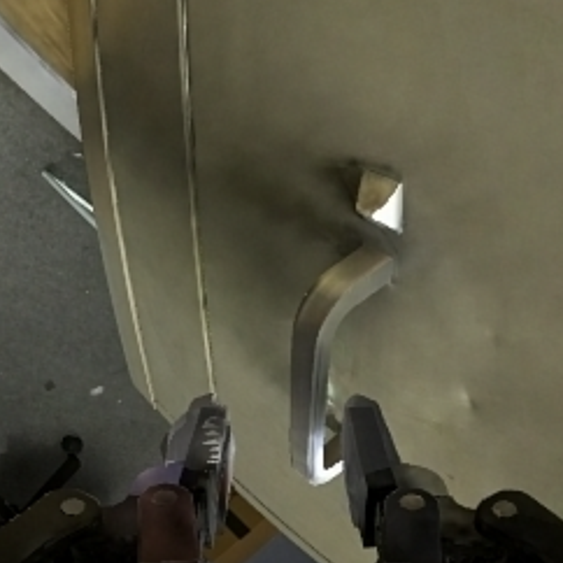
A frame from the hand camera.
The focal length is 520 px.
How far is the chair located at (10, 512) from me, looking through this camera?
Estimated at 56.0 inches.
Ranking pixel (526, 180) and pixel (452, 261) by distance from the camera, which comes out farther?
I'd go with pixel (452, 261).
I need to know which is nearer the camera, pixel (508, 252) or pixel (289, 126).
Should be pixel (508, 252).
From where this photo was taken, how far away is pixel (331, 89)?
That's 5.2 inches.
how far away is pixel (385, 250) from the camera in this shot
Pixel (385, 250) sits about 5.6 inches away.
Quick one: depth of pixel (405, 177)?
Around 5.0 inches.
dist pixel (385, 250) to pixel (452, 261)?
Estimated: 0.9 inches.
